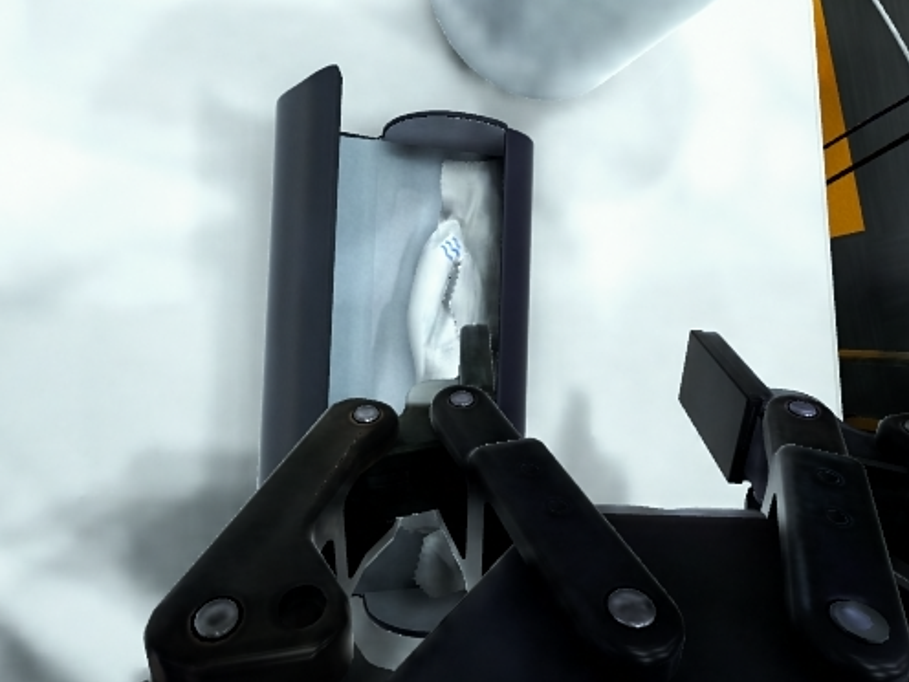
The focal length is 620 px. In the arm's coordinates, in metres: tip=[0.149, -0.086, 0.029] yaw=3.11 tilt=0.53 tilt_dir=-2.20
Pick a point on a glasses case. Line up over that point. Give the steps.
Glasses case: pixel (356, 211)
Spot straight below the gripper: (517, 348)
Gap right in the image ≈ -0.054 m
Gap up in the image ≈ 0.047 m
Image right, in the arm's axes = (cos(yaw), sin(yaw)) = (cos(3.11), sin(3.11)) = (-1.000, 0.032)
Image up, in the arm's axes = (-sin(yaw), cos(yaw)) = (-0.032, -1.000)
Move = gap right × image right + gap up × image up = -0.054 × (-1.000, 0.032) + 0.047 × (-0.032, -1.000) = (0.052, -0.049) m
Goal = tip + move = (0.149, -0.086) + (0.052, -0.049) = (0.201, -0.135) m
Distance to move = √(0.052² + (-0.049)²) = 0.071 m
Lined up before moving (within 0.02 m)? 0.071 ≥ 0.02, so no
